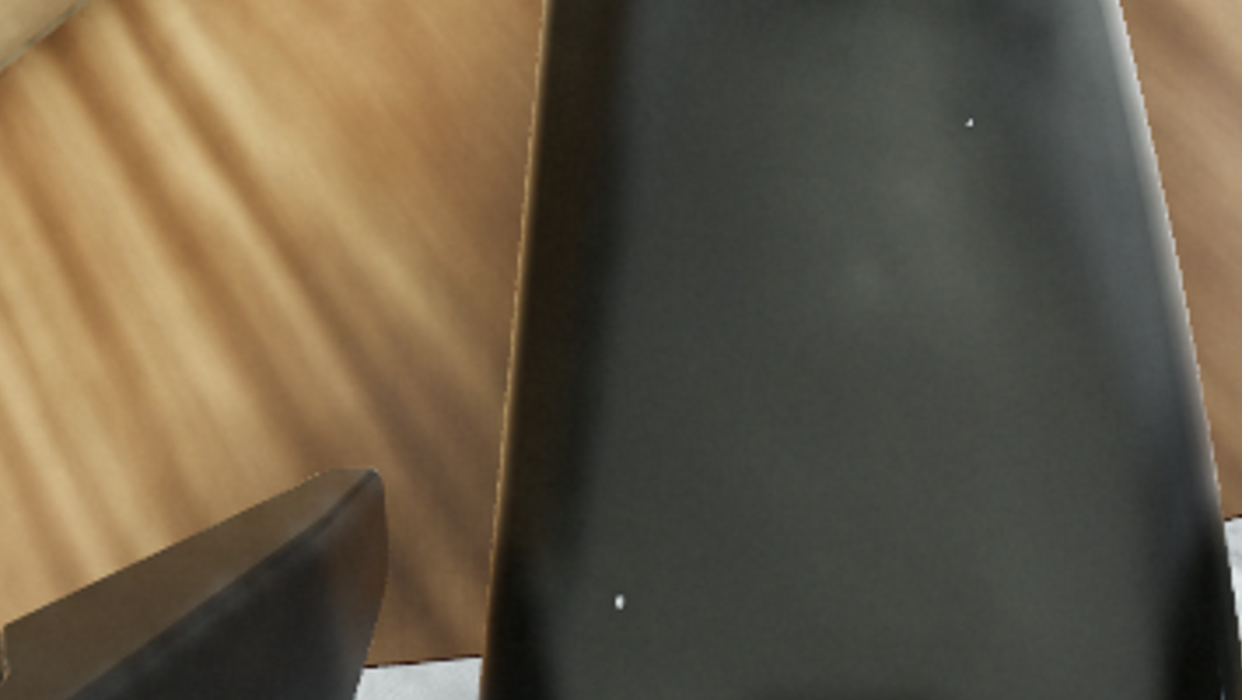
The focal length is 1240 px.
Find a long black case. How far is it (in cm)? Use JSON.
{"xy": [736, 691], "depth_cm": 9.1}
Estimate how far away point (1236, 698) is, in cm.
9.3
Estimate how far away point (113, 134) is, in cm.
15.8
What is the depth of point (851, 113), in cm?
11.6
